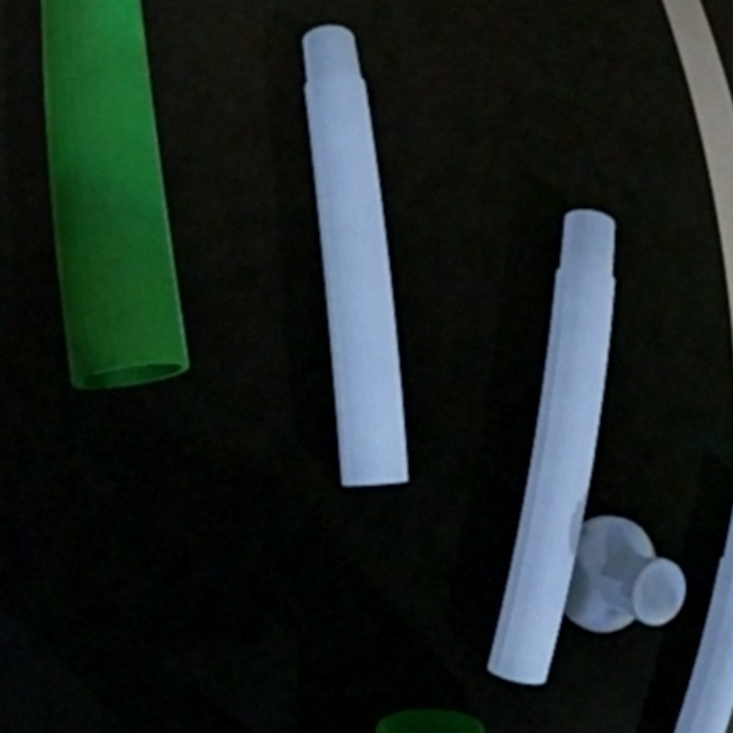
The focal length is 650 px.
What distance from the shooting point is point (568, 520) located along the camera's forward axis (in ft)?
0.551

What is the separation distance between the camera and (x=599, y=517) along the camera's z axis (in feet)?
0.614

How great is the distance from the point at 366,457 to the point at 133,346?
0.063m

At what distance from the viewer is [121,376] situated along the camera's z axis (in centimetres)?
17.0

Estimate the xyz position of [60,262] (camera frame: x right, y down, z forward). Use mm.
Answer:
(-76, -29, 152)

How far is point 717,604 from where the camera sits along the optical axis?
0.181 metres

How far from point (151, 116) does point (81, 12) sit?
40mm

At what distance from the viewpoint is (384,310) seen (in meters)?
0.170

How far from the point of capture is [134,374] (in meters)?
0.172

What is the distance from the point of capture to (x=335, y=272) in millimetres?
171

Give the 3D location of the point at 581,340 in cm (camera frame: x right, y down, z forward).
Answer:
(6.0, -0.9, 17.6)

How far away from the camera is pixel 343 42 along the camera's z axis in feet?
0.594

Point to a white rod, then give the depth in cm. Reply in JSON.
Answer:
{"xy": [581, 373], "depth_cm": 17.5}
